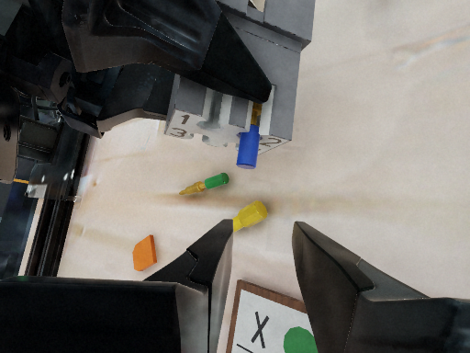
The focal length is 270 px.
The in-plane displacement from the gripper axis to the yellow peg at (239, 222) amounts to 1.1 centimeters to the left and 3.2 centimeters down.
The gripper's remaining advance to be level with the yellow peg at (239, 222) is 7.3 centimeters.
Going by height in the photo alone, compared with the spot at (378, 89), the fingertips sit lower.
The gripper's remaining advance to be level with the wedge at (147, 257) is 12.0 centimeters.
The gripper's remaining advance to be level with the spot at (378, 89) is 7.4 centimeters.
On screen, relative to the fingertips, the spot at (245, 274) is lower.
